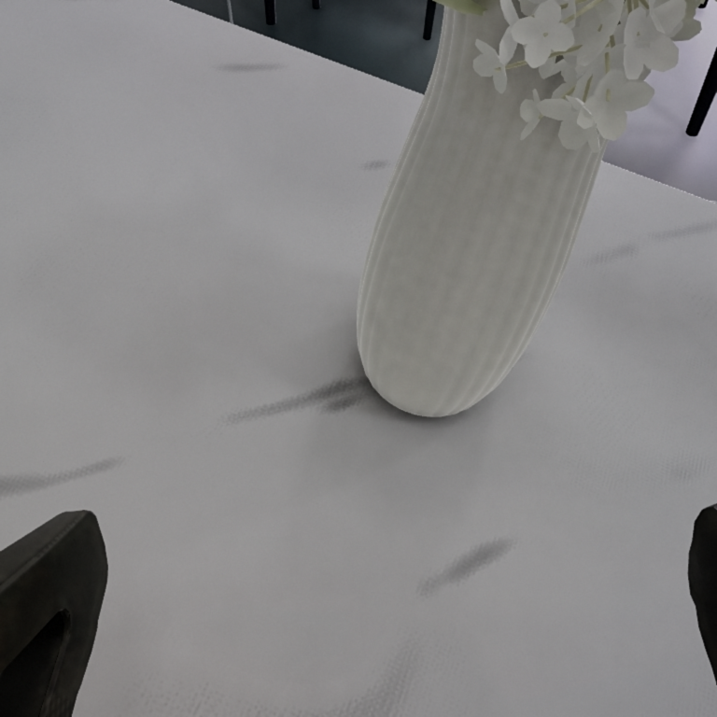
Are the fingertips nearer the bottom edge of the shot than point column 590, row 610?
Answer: no
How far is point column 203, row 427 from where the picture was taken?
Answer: 354 mm
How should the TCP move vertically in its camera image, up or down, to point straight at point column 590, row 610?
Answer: down
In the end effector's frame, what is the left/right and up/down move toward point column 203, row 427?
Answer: left by 91 mm / down by 137 mm
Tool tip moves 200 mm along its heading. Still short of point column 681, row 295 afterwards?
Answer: yes
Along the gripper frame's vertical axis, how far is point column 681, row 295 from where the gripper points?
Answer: down by 112 mm
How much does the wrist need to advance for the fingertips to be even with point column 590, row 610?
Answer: 140 mm
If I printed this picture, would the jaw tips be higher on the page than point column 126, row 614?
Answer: yes
